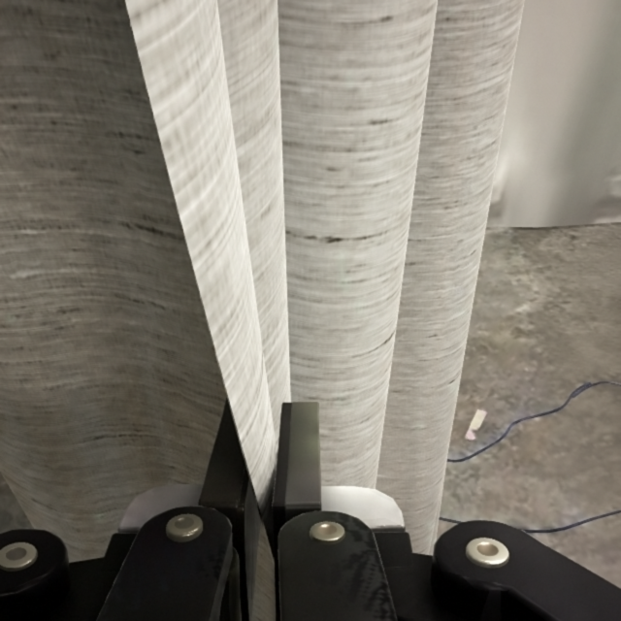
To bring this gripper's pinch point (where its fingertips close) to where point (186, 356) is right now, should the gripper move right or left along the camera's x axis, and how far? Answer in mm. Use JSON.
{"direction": "left", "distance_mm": 35}

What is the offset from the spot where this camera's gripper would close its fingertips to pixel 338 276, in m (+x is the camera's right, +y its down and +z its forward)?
(0.016, -0.038, 0.091)

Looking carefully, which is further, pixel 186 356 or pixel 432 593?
pixel 186 356

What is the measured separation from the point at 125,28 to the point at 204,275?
0.342ft

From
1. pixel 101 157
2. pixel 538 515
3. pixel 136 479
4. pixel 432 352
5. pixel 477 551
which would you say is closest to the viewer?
pixel 477 551

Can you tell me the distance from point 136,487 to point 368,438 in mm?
108

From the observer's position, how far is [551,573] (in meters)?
0.07

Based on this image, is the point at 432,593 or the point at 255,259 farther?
the point at 255,259

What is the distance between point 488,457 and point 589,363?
447mm

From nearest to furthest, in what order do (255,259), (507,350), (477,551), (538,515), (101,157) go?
(477,551) < (255,259) < (101,157) < (538,515) < (507,350)

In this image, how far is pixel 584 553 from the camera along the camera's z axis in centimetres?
147.3

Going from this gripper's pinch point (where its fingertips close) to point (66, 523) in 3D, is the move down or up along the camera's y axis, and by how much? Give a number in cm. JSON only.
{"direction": "down", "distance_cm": 7.6}

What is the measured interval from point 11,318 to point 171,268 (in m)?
0.06

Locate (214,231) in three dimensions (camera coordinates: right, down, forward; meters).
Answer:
(-0.010, -0.008, 0.067)

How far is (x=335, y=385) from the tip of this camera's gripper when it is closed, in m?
0.13

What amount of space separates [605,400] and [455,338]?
1.52 metres

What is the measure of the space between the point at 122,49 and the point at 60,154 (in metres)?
0.04

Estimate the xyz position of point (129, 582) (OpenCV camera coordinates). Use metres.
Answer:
(-0.021, 0.031, 0.076)

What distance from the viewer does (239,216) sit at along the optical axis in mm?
74

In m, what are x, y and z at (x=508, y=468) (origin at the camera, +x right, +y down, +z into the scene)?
(0.483, 0.384, 1.617)

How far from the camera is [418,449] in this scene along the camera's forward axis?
1.657 feet

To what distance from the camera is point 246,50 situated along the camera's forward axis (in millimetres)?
96

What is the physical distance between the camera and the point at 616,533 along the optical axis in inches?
59.27

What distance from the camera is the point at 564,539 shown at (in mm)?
1494

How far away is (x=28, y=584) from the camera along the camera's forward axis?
7.4 centimetres

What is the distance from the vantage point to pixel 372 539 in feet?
0.27

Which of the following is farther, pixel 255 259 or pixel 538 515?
pixel 538 515
